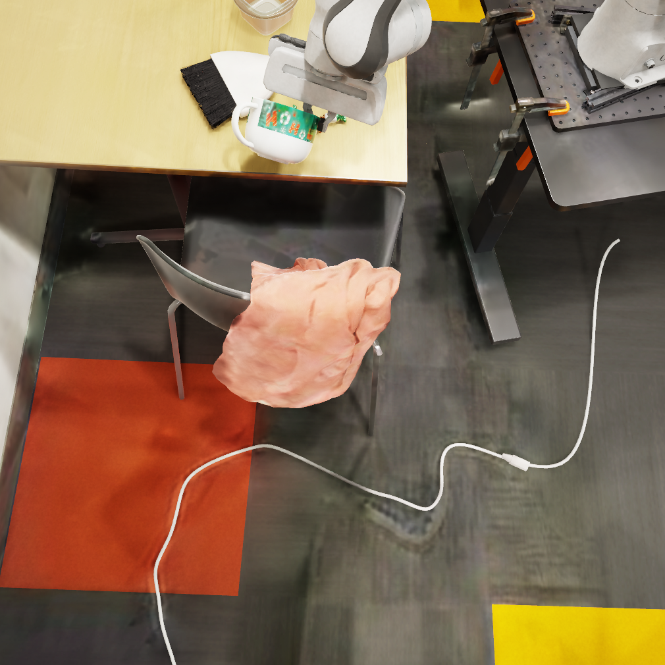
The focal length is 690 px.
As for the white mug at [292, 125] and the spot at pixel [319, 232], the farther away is the spot at pixel [319, 232].
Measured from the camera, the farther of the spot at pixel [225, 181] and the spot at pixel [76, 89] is the spot at pixel [225, 181].
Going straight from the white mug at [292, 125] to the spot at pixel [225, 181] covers 0.45 metres.
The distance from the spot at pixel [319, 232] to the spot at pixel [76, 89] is 0.56 metres.
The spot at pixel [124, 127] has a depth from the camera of 1.29 metres.
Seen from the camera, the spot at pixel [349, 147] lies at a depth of 1.30 metres.
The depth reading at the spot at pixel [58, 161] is 1.26 metres.
